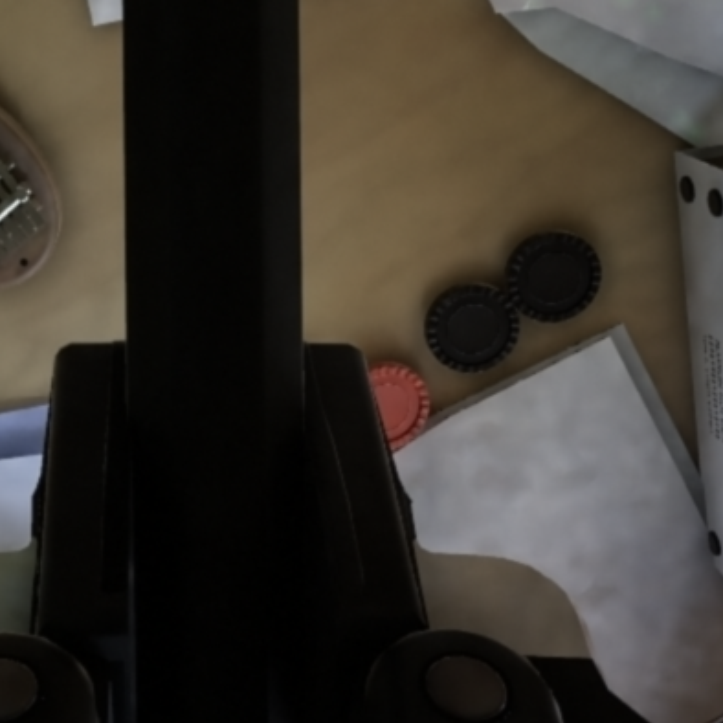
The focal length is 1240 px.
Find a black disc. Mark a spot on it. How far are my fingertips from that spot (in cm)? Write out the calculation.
Where the fingertips would meet: pixel (210, 418), depth ≈ 12.1 cm
Black disc: pixel (547, 283), depth ≈ 42.6 cm
Forward = object depth - fingertip depth = 42.6 - 12.1 = 30.5 cm
Right of the fingertips ≈ 12.3 cm
Down from the fingertips ≈ -2.5 cm
Straight-line distance = √(forward² + right² + down²) = √(30.5² + 12.3² + (-2.5)²) = 33.0 cm
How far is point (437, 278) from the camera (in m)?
0.430
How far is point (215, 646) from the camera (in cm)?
9.7
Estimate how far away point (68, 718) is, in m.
0.075
